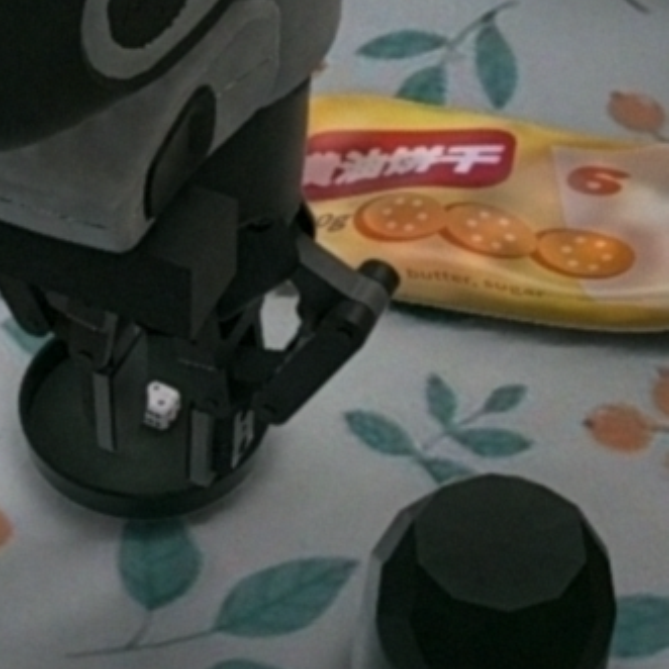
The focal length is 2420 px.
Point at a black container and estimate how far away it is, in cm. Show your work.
Pixel: (510, 566)
Edges: (360, 604), (610, 645)
Size in pixels = √((610 − 360)² + (645 − 604)²) = 253 px
Real size ≈ 7.2 cm
Depth = focal length × real size ÷ size in pixels = 2420 × 7.2 ÷ 253 = 68.9 cm
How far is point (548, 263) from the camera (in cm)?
82.0
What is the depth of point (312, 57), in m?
0.587
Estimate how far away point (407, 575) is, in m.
0.691
